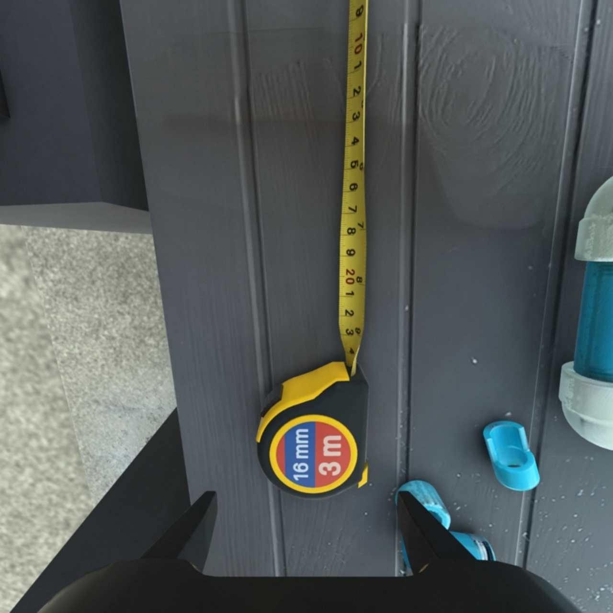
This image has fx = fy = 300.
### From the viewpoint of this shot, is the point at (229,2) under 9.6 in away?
Yep

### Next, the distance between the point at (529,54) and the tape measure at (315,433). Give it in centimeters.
It's about 20.3 cm.

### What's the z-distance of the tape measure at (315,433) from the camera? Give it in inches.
Depth: 5.6 in.

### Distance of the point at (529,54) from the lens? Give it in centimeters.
I'd estimate 14.1 cm.

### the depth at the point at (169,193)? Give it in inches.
Roughly 6.0 in.

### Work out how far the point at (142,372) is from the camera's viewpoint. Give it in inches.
It's 37.8 in away.

